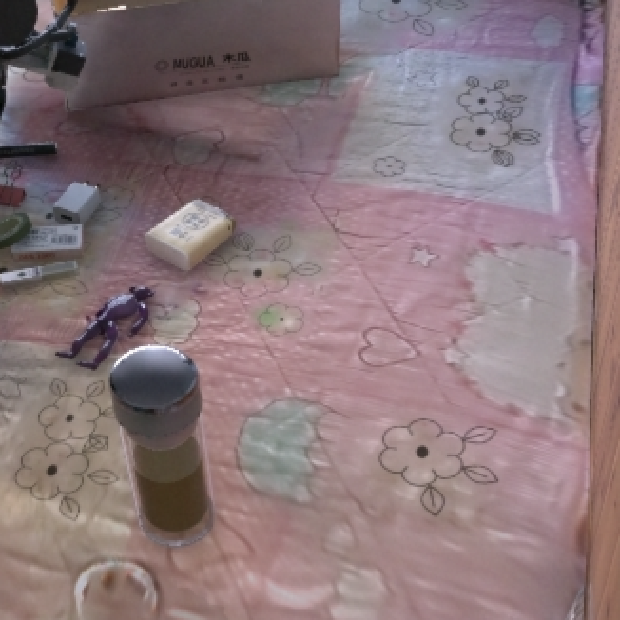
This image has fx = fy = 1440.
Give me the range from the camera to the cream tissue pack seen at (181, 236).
1.40 meters
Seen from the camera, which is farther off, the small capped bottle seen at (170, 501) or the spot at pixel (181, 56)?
the spot at pixel (181, 56)
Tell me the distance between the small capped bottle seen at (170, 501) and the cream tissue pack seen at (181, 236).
0.37 meters
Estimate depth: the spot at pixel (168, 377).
1.05 meters
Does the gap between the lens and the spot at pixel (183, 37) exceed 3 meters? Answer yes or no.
no
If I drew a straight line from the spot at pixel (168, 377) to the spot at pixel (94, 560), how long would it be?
0.20 meters
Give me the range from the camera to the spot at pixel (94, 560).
1.15 meters
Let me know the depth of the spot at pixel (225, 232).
1.42 meters
